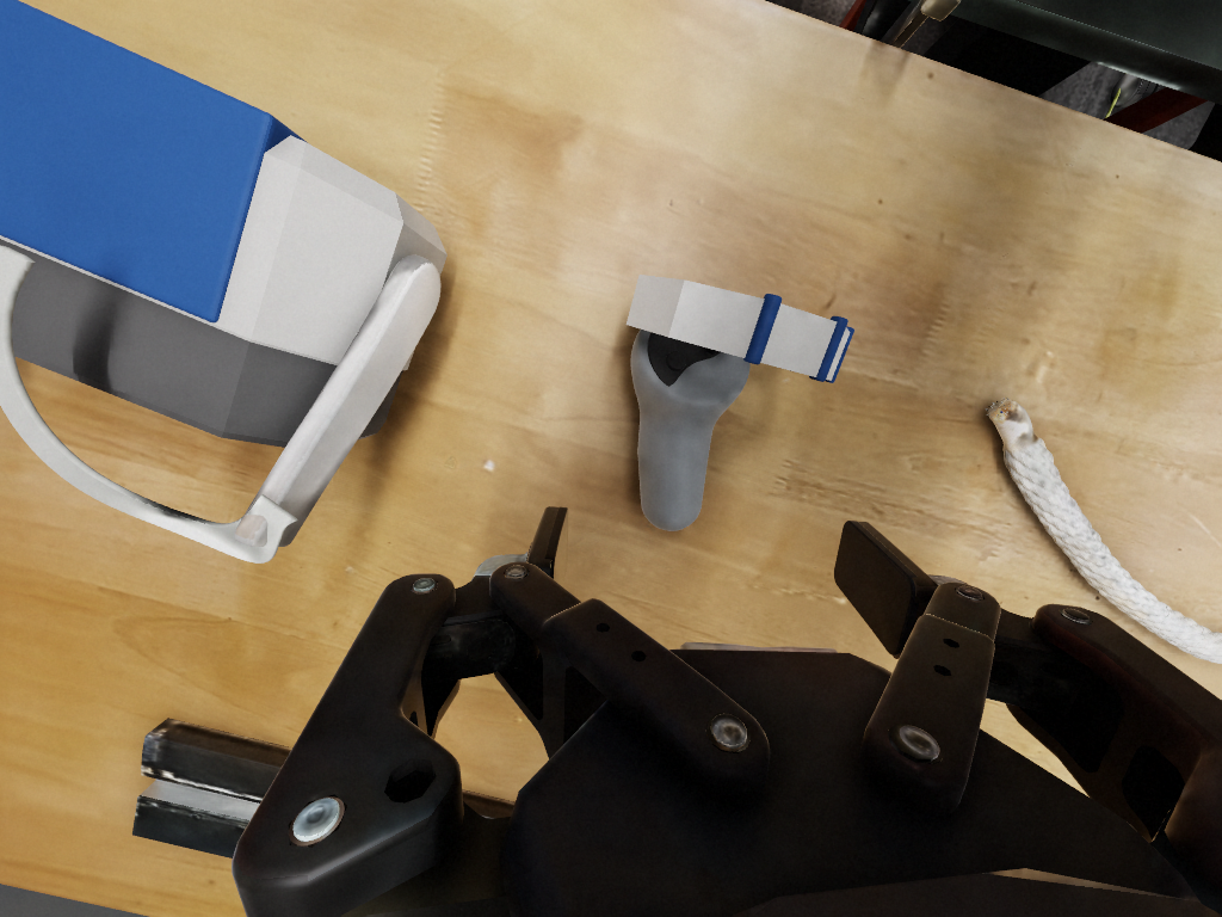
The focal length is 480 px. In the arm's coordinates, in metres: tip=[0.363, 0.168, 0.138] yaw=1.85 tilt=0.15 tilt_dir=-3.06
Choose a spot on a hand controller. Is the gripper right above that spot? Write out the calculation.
Hand controller: at (678, 325)
Spot straight below the gripper: (674, 480)
Error right in the picture ≈ -0.008 m
Error up in the picture ≈ 0.066 m
Picture right, in the arm's axes = (cos(yaw), sin(yaw)) = (cos(1.85), sin(1.85)) = (-0.276, 0.961)
Picture up, in the arm's axes = (-sin(yaw), cos(yaw)) = (-0.961, -0.276)
Move = error right × picture right + error up × picture up = -0.008 × (-0.276, 0.961) + 0.066 × (-0.961, -0.276) = (-0.061, -0.026) m
Goal = tip + move = (0.363, 0.168) + (-0.061, -0.026) = (0.302, 0.142) m
Length of the move = √((-0.061)² + (-0.026)²) = 0.066 m
Lined up (within 0.02 m)? 0.066 ≥ 0.02, so no
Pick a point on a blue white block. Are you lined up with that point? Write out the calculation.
Blue white block: at (140, 275)
Spot straight below the gripper: (674, 480)
Error right in the picture ≈ -0.179 m
Error up in the picture ≈ 0.074 m
Picture right, in the arm's axes = (cos(yaw), sin(yaw)) = (cos(1.85), sin(1.85)) = (-0.276, 0.961)
Picture up, in the arm's axes = (-sin(yaw), cos(yaw)) = (-0.961, -0.276)
Move = error right × picture right + error up × picture up = -0.179 × (-0.276, 0.961) + 0.074 × (-0.961, -0.276) = (-0.022, -0.192) m
Goal = tip + move = (0.363, 0.168) + (-0.022, -0.192) = (0.341, -0.024) m
Length of the move = √((-0.022)² + (-0.192)²) = 0.193 m
Lined up (within 0.02 m)? 0.193 ≥ 0.02, so no
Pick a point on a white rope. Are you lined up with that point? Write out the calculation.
White rope: at (1053, 497)
Spot straight below the gripper: (674, 480)
Error right in the picture ≈ 0.199 m
Error up in the picture ≈ -0.008 m
Picture right, in the arm's axes = (cos(yaw), sin(yaw)) = (cos(1.85), sin(1.85)) = (-0.276, 0.961)
Picture up, in the arm's axes = (-sin(yaw), cos(yaw)) = (-0.961, -0.276)
Move = error right × picture right + error up × picture up = 0.199 × (-0.276, 0.961) + (-0.008) × (-0.961, -0.276) = (-0.047, 0.193) m
Goal = tip + move = (0.363, 0.168) + (-0.047, 0.193) = (0.316, 0.361) m
Length of the move = √((-0.047)² + 0.193²) = 0.199 m
Lined up (within 0.02 m)? 0.199 ≥ 0.02, so no
